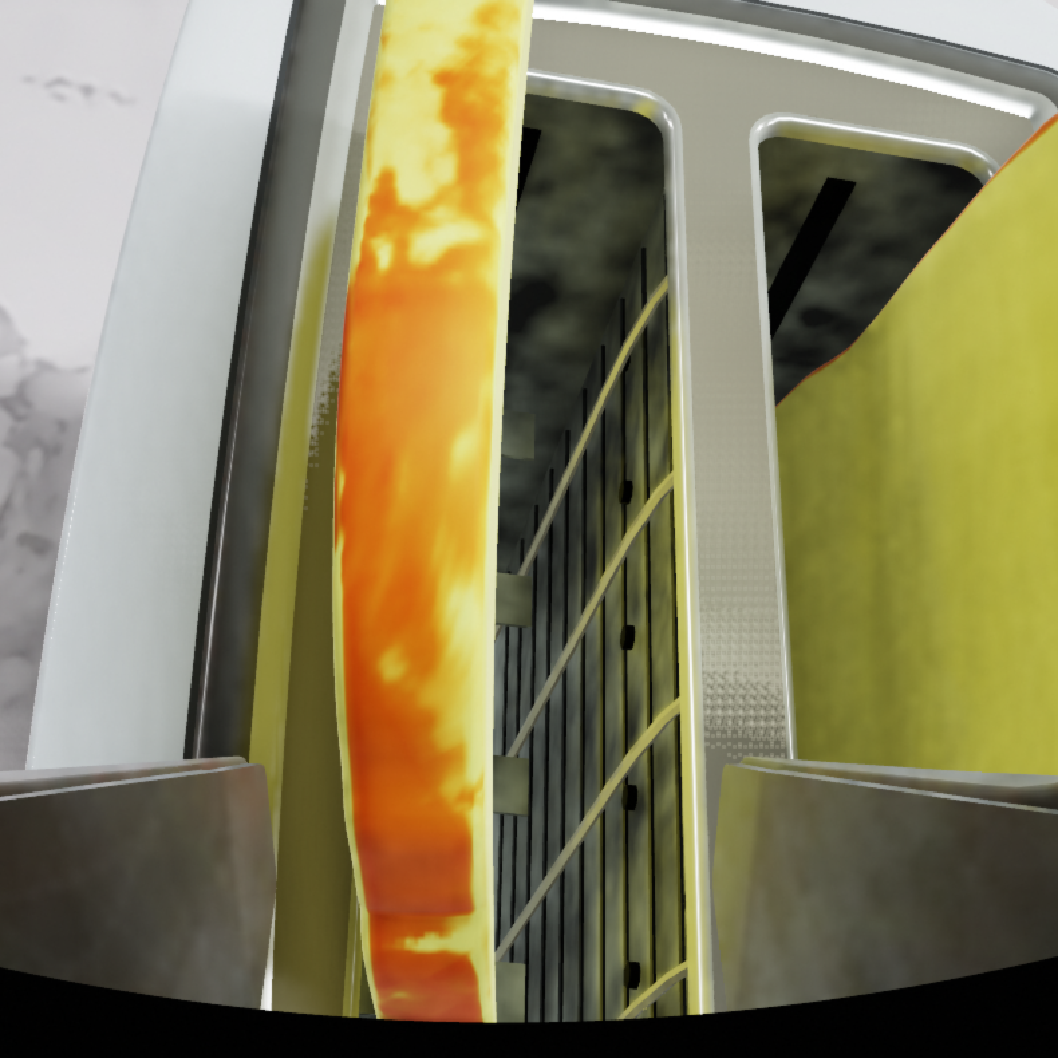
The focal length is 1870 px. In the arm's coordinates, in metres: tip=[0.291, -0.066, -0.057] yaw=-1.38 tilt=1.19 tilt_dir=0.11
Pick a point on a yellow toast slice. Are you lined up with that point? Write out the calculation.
Yellow toast slice: at (425, 123)
Where the gripper would land if it went straight down: (434, 932)
Gap right in the picture ≈ -0.009 m
Gap up in the picture ≈ 0.042 m
Picture right, in the arm's axes = (cos(yaw), sin(yaw)) = (cos(-1.38), sin(-1.38)) = (0.190, -0.982)
Picture up, in the arm's axes = (-sin(yaw), cos(yaw)) = (0.982, 0.190)
Move = gap right × picture right + gap up × picture up = -0.009 × (0.190, -0.982) + 0.042 × (0.982, 0.190) = (0.040, 0.017) m
Target = tip + move = (0.291, -0.066) + (0.040, 0.017) = (0.331, -0.049) m
Distance to move = √(0.040² + 0.017²) = 0.043 m
Lined up (within 0.02 m)? 0.043 ≥ 0.02, so no
